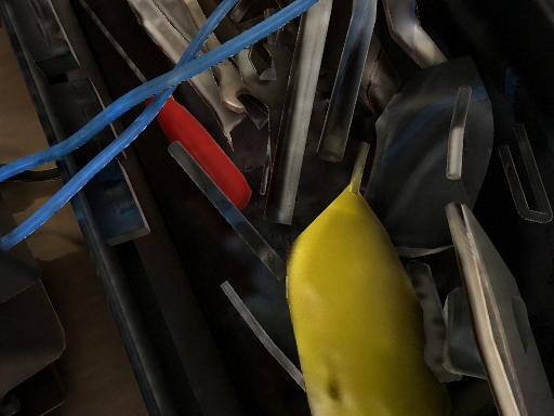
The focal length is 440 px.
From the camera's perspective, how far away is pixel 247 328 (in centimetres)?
16.9

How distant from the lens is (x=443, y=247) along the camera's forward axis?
13.9 cm

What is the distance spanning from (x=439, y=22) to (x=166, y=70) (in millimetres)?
139

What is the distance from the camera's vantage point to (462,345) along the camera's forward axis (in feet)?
0.448

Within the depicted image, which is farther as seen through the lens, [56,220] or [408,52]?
[56,220]

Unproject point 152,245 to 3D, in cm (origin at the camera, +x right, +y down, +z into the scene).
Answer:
(-4.6, 1.4, 16.1)

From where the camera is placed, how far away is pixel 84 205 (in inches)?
4.73

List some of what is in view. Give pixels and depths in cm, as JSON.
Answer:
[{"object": "dark u-shaped rod", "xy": [528, 157], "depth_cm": 14.7}, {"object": "long thin dark strip", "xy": [273, 263], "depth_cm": 13.9}]

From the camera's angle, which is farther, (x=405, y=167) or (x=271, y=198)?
(x=271, y=198)

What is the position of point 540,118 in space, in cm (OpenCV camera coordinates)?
(9.8, -3.3, 16.3)

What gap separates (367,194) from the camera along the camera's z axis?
0.531 ft

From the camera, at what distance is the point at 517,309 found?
5.44 inches

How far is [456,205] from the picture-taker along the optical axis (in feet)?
0.413

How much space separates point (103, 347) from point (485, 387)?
174 millimetres

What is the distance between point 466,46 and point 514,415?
0.454 ft

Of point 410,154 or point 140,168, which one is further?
point 140,168

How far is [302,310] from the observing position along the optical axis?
13.4 cm

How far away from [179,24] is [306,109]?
0.094 m
